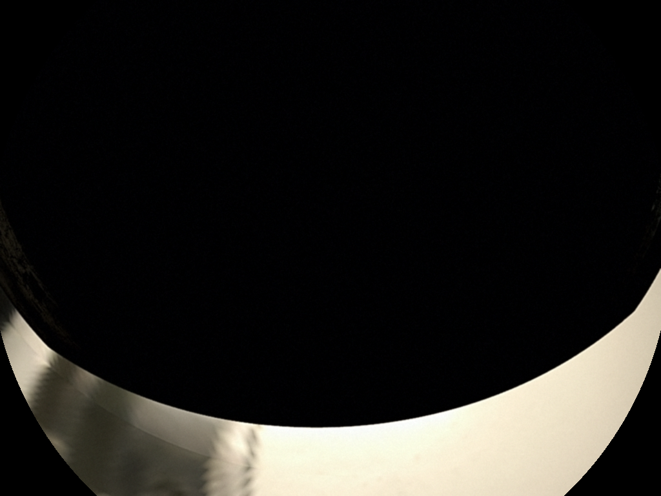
Operator: hey which is further back, pixel (299, 266) or pixel (432, 106)
Robot: pixel (299, 266)
Operator: Let me know the depth of pixel (362, 75). No need to be exact.
Robot: ~8 inches
Operator: How far away from the viewer does pixel (593, 245) sit? No need to be exact.
Robot: ~13 inches
Operator: How far is pixel (365, 250) from where the picture was taken? No need to be exact.
Robot: ~13 inches
Operator: i need the depth for pixel (203, 264)
No need to be exact.
Robot: ~14 inches
